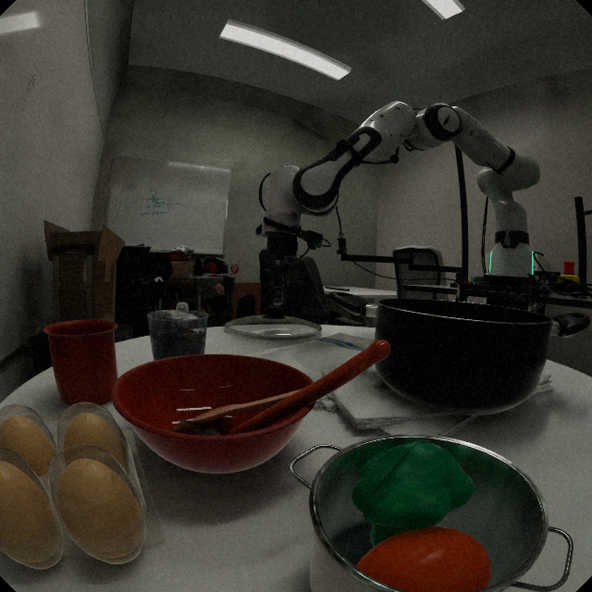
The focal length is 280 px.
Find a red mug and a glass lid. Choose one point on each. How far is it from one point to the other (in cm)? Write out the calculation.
Red mug: at (79, 341), depth: about 21.2 cm
Glass lid: at (261, 324), depth: about 63.3 cm
Gap in the image plane: about 13.2 cm
Depth gap = 63.3 - 21.2 = 42.1 cm
Total distance = sqrt(gap in the image plane^2 + depth gap^2) = sqrt(13.2^2 + 42.1^2) = 44.1 cm
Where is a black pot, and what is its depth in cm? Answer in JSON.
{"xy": [462, 341], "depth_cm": 22.4}
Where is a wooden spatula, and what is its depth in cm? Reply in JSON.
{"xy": [253, 405], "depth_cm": 21.1}
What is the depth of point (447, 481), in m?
0.082
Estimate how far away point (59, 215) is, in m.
1.124
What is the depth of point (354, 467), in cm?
11.4
